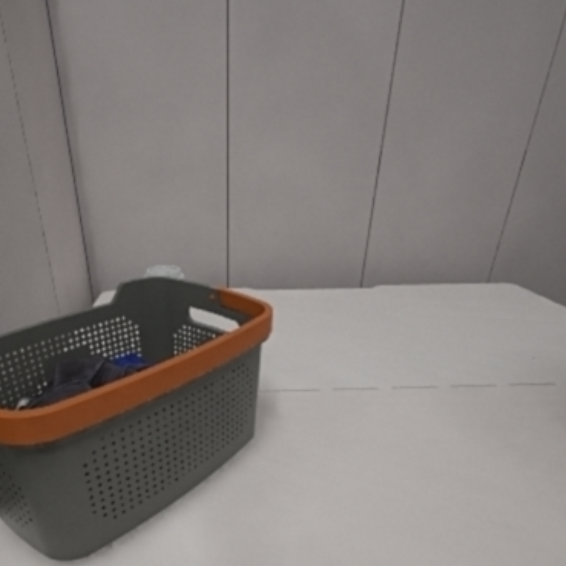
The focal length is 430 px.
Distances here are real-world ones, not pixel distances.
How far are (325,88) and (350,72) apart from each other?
0.067 m

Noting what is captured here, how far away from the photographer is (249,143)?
4.172 feet

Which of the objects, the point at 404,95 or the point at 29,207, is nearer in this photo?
the point at 29,207

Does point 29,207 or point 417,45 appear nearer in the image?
point 29,207

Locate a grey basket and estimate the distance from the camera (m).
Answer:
(31, 451), 0.314 m

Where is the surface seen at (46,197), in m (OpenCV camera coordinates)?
(-0.491, -0.162, 0.872)

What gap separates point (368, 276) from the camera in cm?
143.5

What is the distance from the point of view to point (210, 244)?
4.327ft

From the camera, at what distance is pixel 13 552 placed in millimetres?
364

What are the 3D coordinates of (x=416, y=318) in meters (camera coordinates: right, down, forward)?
(0.307, 0.109, 1.116)

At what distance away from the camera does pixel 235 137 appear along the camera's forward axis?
1261 millimetres

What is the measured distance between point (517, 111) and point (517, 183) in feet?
0.617

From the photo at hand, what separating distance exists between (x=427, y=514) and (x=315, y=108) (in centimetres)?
106.5

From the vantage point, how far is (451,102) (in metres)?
1.348

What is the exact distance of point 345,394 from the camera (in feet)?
2.409

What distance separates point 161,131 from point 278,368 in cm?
75.2

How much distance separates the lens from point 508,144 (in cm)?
141.8
